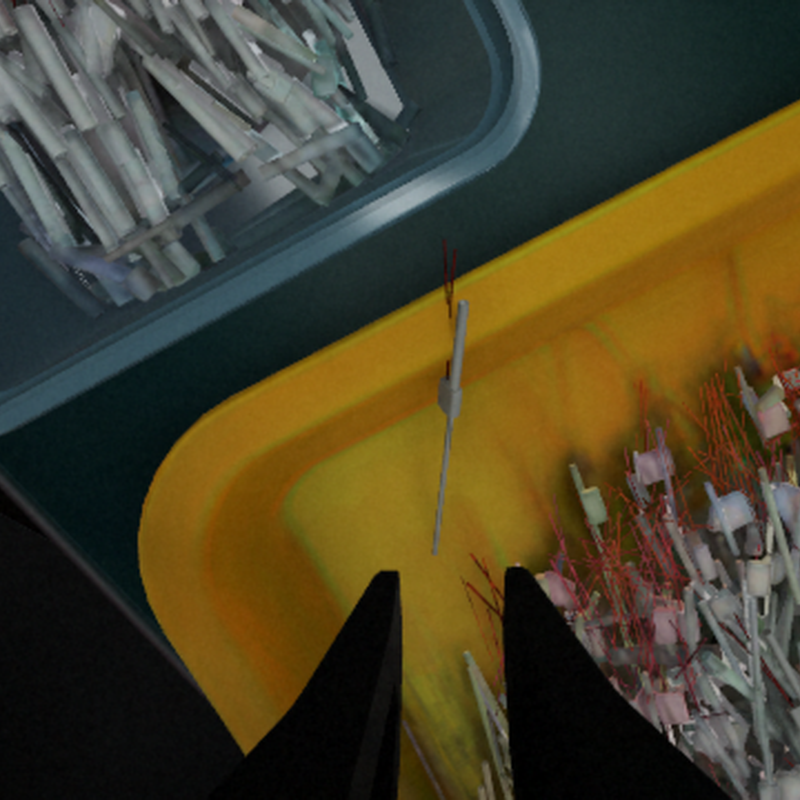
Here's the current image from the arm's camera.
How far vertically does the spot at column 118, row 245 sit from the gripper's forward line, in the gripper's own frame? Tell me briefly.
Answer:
29 mm up.
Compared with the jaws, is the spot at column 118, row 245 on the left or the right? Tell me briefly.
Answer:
For the spot at column 118, row 245, it's left.
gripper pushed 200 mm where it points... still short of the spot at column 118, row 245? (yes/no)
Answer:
no
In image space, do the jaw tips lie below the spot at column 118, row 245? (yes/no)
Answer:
Yes.
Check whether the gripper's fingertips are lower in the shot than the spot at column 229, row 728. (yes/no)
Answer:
No.
